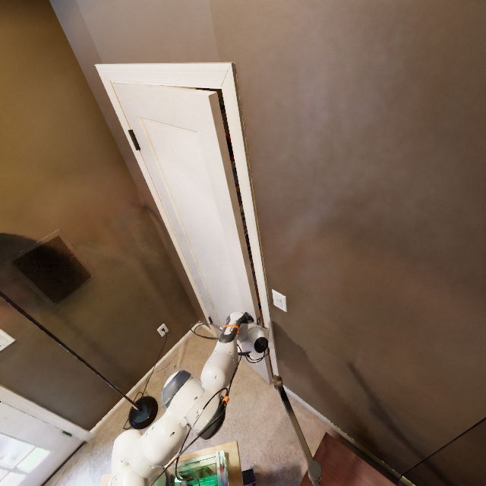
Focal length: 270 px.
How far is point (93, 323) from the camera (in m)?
1.677
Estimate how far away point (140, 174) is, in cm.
143.3
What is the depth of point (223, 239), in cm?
121.7
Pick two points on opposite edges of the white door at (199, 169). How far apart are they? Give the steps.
Actual size ≈ 112.7 cm
Edges: (164, 85), (261, 318)
Size in pixels = √((261 - 164)² + (318 - 85)²) = 252 px
